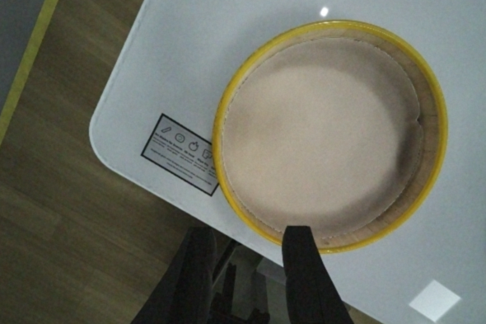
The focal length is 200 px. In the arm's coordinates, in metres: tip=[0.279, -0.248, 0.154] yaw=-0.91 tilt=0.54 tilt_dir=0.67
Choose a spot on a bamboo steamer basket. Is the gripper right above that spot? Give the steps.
Bamboo steamer basket: at (432, 113)
Going straight down, the gripper lands at: (251, 181)
Error right in the image ≈ 0.165 m
Error up in the image ≈ 0.073 m
Image right, in the arm's axes = (cos(yaw), sin(yaw)) = (cos(-0.91), sin(-0.91)) = (0.614, -0.790)
Image up, in the arm's axes = (-sin(yaw), cos(yaw)) = (0.790, 0.614)
Move = error right × image right + error up × image up = 0.165 × (0.614, -0.790) + 0.073 × (0.790, 0.614) = (0.159, -0.086) m
Goal = tip + move = (0.279, -0.248) + (0.159, -0.086) = (0.438, -0.334) m
Distance to move = √(0.159² + (-0.086)²) = 0.181 m
Lined up (within 0.02 m)? 0.181 ≥ 0.02, so no
